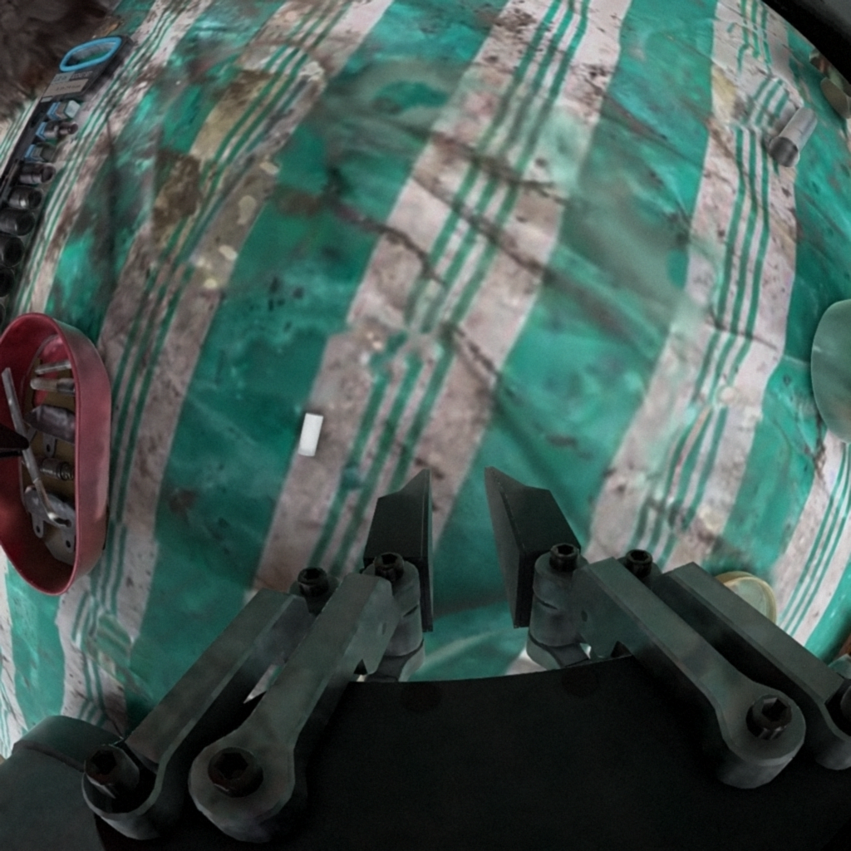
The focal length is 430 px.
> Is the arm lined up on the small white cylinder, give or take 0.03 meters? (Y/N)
N
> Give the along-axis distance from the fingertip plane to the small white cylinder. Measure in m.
about 0.081 meters
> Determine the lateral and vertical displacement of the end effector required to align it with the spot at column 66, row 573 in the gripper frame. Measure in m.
left by 0.285 meters, down by 0.119 meters
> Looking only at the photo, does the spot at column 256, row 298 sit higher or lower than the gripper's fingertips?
higher
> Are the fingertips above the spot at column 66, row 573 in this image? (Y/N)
Y
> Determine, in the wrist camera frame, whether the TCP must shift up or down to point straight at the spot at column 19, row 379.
up
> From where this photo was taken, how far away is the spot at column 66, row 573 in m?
about 0.229 meters
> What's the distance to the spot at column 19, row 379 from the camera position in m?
about 0.223 meters
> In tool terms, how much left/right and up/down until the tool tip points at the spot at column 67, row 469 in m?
left by 0.260 meters, down by 0.038 meters
